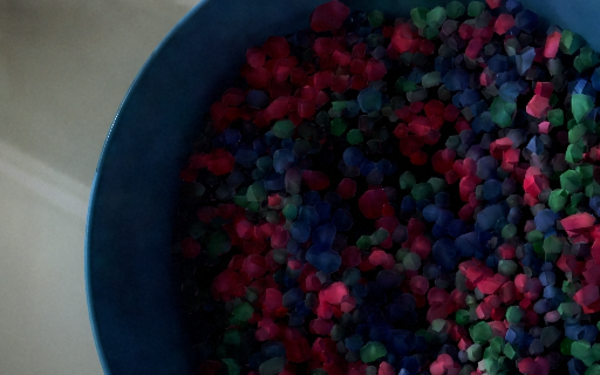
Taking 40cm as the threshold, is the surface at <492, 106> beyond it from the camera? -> no
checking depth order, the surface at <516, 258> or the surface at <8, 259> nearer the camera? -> the surface at <516, 258>
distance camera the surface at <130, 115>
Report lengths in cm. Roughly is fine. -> 32cm
